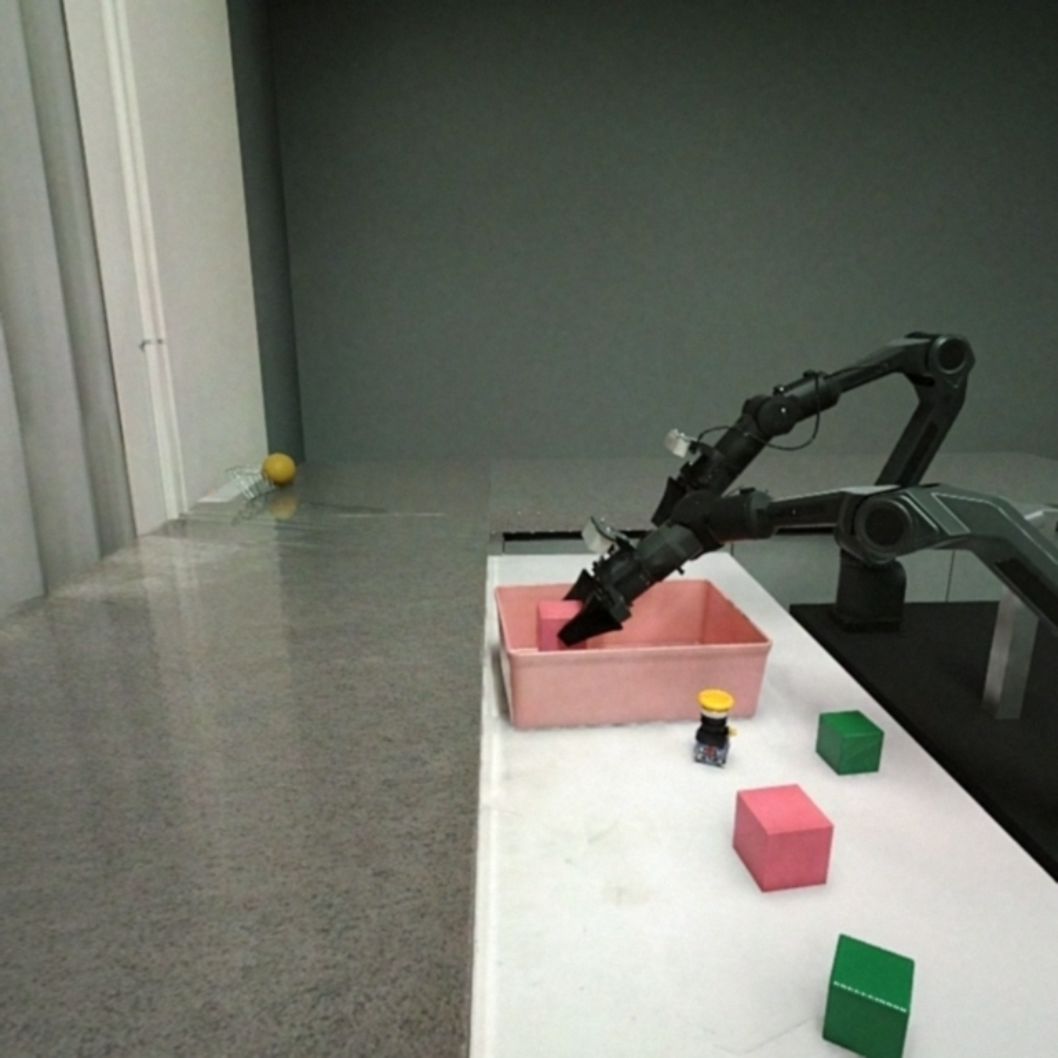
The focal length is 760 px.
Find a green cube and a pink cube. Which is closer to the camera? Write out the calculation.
Green cube: at (841, 729), depth ~ 79.7 cm
Pink cube: at (801, 850), depth ~ 63.1 cm
Depths: 63.1 < 79.7
Answer: pink cube
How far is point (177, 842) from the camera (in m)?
0.555
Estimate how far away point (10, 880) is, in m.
0.518
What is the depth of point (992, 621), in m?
1.219
